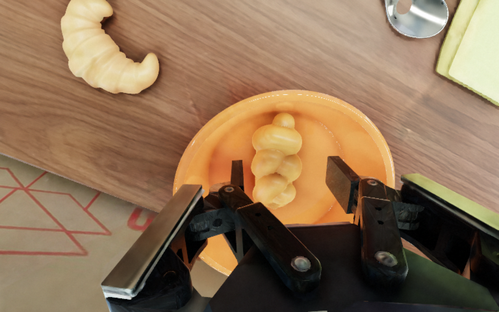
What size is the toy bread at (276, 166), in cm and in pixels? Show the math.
Actual size ~ 7.6 cm
Opposite edges: (276, 115), (276, 208)
Size in the image = 208 - 115 = 93 px
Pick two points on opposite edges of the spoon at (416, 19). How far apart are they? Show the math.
Actual size ~ 3.9 cm
Opposite edges: (388, 19), (447, 19)
Size in the image = 447 - 388 = 59 px
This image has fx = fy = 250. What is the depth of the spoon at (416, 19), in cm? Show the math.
Depth = focal length * actual size / size in the image = 250 * 3.9 / 59 = 16.5 cm
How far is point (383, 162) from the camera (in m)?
0.172
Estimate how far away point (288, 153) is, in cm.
18.4
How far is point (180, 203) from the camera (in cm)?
10.5
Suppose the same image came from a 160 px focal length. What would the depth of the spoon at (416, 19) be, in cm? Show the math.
Depth = focal length * actual size / size in the image = 160 * 3.9 / 59 = 10.6 cm
